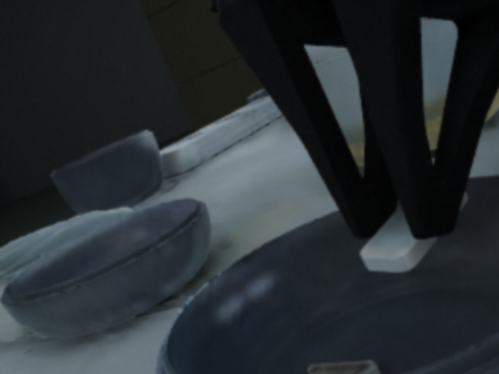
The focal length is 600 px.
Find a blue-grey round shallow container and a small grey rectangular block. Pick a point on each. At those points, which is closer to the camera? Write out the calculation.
Blue-grey round shallow container: pixel (137, 276), depth ≈ 33.2 cm
Small grey rectangular block: pixel (398, 238), depth ≈ 16.9 cm
Depths: 16.9 < 33.2
Closer: small grey rectangular block
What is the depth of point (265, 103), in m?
1.00
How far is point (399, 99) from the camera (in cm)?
14.5
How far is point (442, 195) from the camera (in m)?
0.16
